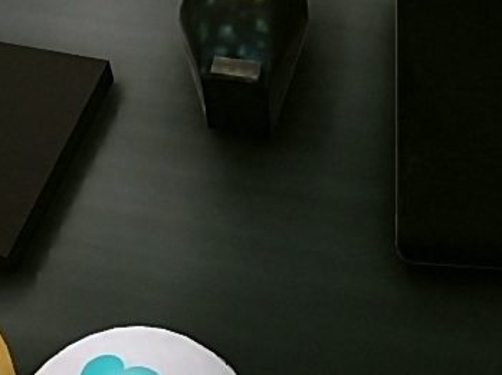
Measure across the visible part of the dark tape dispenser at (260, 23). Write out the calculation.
Physical size ≈ 6.8 cm
Edge pixels: (179, 12), (306, 30)
Apparent size = √((306 - 179)² + (30 - 12)²) = 128 px
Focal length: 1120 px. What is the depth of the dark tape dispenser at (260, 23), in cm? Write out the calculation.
Depth = focal length · physical size / apparent size = 1120 · 6.8 / 128 = 59.5 cm
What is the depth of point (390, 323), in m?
0.526
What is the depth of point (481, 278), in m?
0.534
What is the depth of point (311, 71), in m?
0.616
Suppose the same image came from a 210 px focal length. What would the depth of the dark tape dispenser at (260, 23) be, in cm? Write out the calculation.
Depth = focal length · physical size / apparent size = 210 · 6.8 / 128 = 11.2 cm
